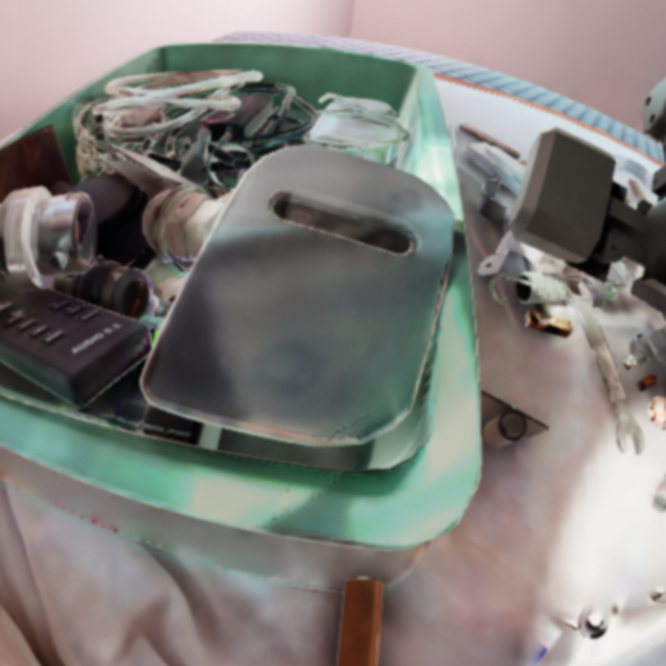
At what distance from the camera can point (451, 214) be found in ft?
0.380

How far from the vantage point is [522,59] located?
134.8cm

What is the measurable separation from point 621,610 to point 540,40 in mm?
2036

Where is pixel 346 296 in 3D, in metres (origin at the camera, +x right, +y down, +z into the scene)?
(0.004, -0.009, 0.100)

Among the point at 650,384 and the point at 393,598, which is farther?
the point at 650,384

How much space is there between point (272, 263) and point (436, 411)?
5.9 centimetres

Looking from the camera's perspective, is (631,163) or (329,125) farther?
(631,163)

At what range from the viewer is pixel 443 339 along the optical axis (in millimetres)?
112

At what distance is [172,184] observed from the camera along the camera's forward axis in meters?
0.200

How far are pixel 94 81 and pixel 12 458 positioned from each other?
0.288 m

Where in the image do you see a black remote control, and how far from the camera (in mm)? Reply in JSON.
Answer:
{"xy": [87, 339], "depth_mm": 116}

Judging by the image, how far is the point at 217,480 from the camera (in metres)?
0.083

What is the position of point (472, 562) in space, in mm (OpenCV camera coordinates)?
(55, 92, 129)

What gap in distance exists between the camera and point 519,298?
0.218 m

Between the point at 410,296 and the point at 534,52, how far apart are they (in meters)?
1.988

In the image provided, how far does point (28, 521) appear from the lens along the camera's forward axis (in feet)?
0.386

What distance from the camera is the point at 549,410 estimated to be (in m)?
0.175

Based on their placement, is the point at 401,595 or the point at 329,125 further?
the point at 329,125

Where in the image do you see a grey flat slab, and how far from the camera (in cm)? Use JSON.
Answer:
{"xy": [334, 298], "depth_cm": 10.0}
